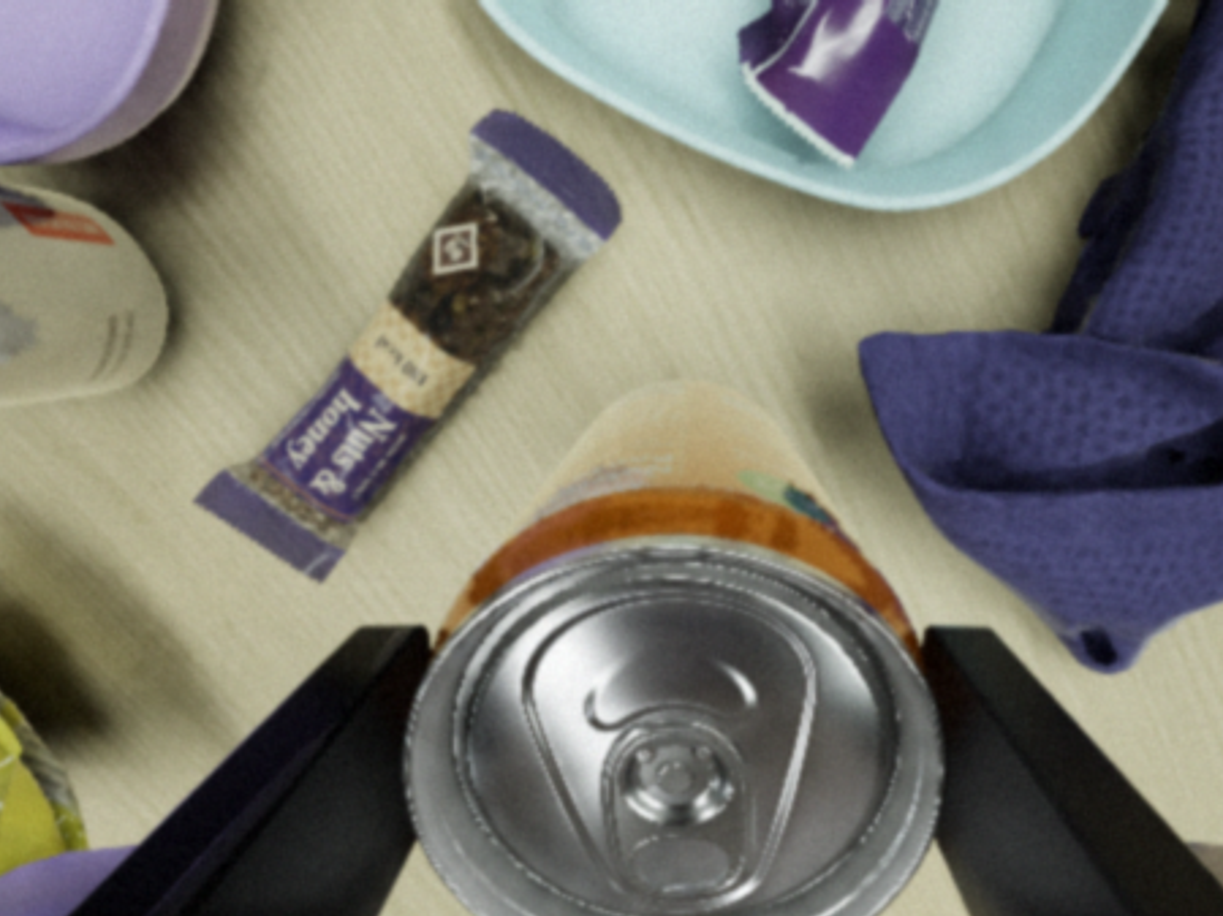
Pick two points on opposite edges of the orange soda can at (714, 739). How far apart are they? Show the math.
Real size ≈ 5.6 cm
Opposite edges: (486, 557), (902, 889)
Size in the image = √((902 − 486)² + (889 − 557)²) = 532 px
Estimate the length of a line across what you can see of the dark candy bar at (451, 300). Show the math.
Real size ≈ 15.6 cm
Opposite edges: (265, 551), (567, 146)
Size in the image = √((567 − 265)² + (551 − 146)²) = 505 px
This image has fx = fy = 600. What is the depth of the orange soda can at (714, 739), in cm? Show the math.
Depth = focal length × real size ÷ size in the image = 600 × 5.6 ÷ 532 = 6.3 cm
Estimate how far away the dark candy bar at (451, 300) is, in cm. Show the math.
Depth = focal length × real size ÷ size in the image = 600 × 15.6 ÷ 505 = 18.5 cm
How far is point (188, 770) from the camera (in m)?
0.239
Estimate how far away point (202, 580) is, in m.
0.216
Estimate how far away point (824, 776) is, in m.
0.063
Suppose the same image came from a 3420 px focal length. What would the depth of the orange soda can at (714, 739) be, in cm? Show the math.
Depth = focal length × real size ÷ size in the image = 3420 × 5.6 ÷ 532 = 36.0 cm
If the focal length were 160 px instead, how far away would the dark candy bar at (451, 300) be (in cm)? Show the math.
Depth = focal length × real size ÷ size in the image = 160 × 15.6 ÷ 505 = 4.9 cm
